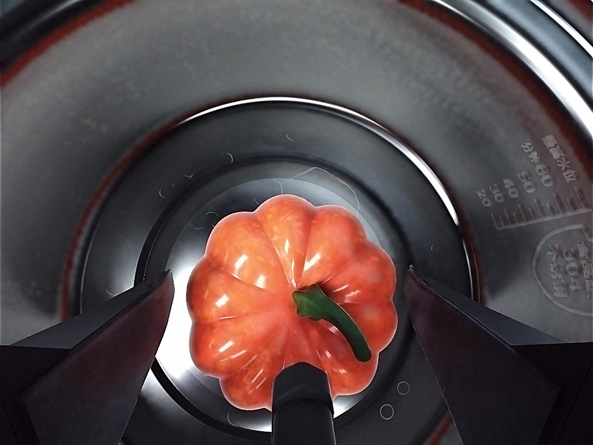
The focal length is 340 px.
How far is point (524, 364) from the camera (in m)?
0.075
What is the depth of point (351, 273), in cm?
11.2
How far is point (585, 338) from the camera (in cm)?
11.0
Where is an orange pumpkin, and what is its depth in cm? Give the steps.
Location: (299, 286)
Edges: (187, 308), (393, 295)
Apparent size = sqrt((393 - 187)**2 + (308 - 295)**2) = 206 px
Physical size ~ 6.9 cm
Depth = focal length * physical size / apparent size = 340 * 6.9 / 206 = 11.4 cm
